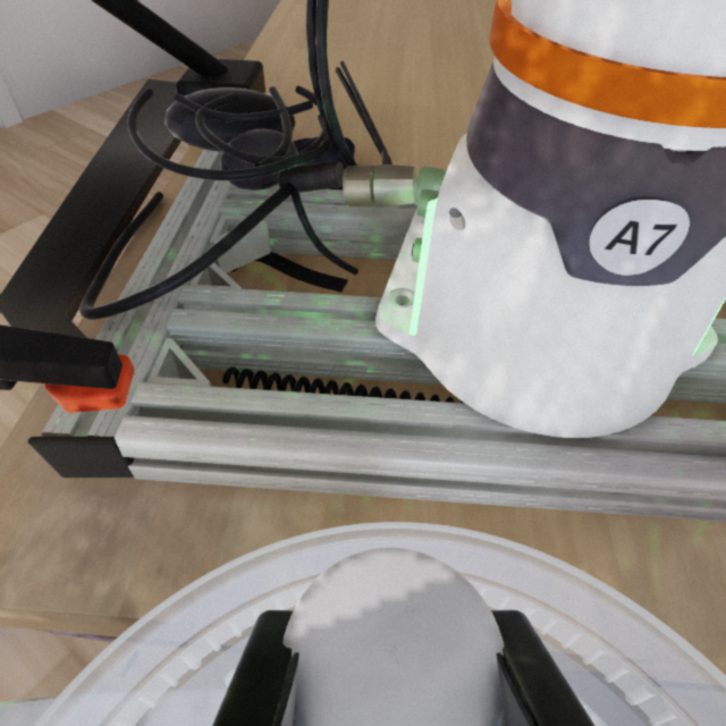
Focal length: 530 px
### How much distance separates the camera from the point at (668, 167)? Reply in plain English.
About 0.17 m from the camera.

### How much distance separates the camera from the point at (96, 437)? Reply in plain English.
About 0.25 m from the camera.

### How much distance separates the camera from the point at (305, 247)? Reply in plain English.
About 0.41 m from the camera.

